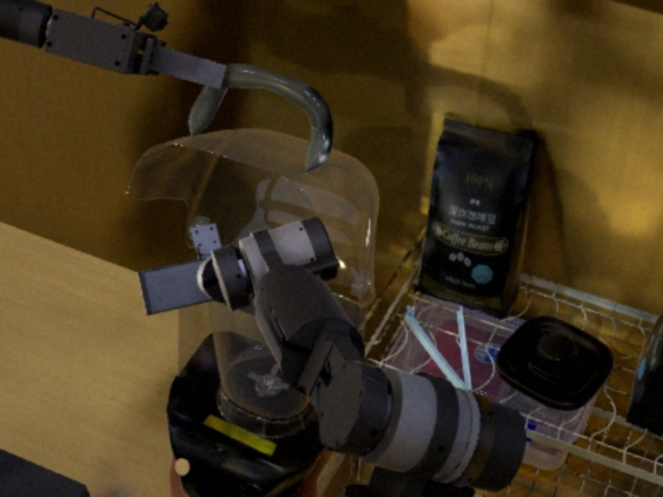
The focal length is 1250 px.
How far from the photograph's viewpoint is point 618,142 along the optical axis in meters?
1.408

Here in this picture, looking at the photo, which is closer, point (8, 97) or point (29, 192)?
point (8, 97)

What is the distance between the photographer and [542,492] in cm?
169.3

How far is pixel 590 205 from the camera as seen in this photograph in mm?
1483

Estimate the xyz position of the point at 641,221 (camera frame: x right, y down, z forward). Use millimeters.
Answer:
(364, -32, 1465)

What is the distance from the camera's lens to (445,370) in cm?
146.6

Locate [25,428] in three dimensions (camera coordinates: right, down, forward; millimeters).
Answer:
(-431, 254, 1758)

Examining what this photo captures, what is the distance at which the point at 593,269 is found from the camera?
154.8 cm

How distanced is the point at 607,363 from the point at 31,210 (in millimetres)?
986

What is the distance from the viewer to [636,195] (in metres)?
1.444

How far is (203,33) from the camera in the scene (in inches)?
62.32

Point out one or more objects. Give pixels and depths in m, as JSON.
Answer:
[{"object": "light blue bag clip", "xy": [427, 340], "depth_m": 1.496}]

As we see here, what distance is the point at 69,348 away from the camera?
1865 mm

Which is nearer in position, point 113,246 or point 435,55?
point 435,55

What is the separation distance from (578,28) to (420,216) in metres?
0.376

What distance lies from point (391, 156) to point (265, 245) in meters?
0.520

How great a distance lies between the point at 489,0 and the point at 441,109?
171 millimetres

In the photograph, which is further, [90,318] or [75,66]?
[90,318]
